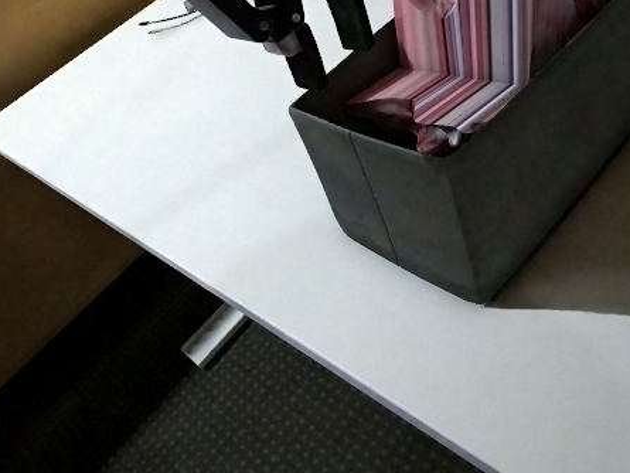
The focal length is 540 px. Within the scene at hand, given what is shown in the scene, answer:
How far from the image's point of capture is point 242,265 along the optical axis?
483mm

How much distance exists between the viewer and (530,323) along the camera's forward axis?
0.358 meters

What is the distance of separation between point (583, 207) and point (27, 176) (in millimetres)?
1137

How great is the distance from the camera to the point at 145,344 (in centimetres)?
157.7

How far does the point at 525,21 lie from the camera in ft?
1.099

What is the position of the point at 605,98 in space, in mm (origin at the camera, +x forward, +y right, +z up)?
(381, 201, 96)

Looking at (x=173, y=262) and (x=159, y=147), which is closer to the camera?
(x=173, y=262)

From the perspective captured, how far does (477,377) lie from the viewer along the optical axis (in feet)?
1.135

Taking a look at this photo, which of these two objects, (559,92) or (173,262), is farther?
(173,262)

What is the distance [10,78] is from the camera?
3.523ft

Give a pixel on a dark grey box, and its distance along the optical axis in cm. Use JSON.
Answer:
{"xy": [603, 95], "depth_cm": 37.7}

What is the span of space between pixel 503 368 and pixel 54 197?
115.2cm

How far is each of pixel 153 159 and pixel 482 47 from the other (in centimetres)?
44.2

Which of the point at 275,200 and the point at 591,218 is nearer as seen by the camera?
the point at 591,218

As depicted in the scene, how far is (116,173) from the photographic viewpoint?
678 millimetres

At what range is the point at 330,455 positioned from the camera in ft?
3.881

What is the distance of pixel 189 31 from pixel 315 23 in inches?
11.33

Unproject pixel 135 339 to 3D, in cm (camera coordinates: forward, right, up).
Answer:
(160.6, -54.1, -30.7)
